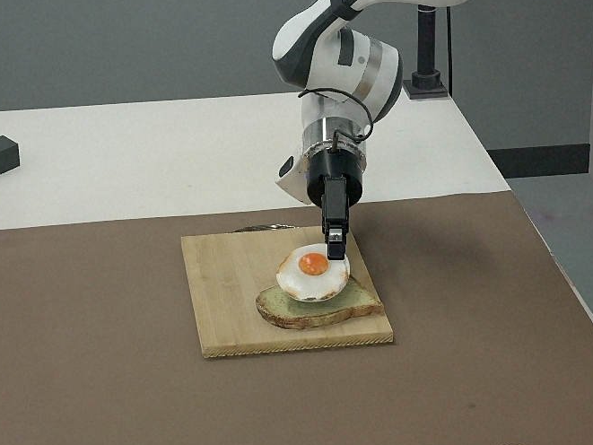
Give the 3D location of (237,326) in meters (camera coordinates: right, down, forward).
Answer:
(-0.075, 0.131, 2.197)

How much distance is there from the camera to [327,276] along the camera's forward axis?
221.2 centimetres

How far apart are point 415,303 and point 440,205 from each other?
0.32 m

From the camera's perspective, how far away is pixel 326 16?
2.27 metres

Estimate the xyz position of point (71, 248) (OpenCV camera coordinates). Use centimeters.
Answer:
(-31.6, 3.7, 244.5)

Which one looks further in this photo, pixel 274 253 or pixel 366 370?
pixel 274 253

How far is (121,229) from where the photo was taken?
2506mm

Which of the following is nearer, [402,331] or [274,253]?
[402,331]

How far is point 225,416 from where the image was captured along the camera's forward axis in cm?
202.3

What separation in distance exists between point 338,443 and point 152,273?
507mm

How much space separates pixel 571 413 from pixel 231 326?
44.8cm

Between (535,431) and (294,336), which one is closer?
(535,431)

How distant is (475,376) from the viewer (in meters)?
2.10

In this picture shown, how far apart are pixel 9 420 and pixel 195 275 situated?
1.301ft

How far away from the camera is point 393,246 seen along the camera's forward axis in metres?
2.44

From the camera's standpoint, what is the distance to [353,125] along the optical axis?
2.37 m

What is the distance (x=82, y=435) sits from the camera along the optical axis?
1.99 m
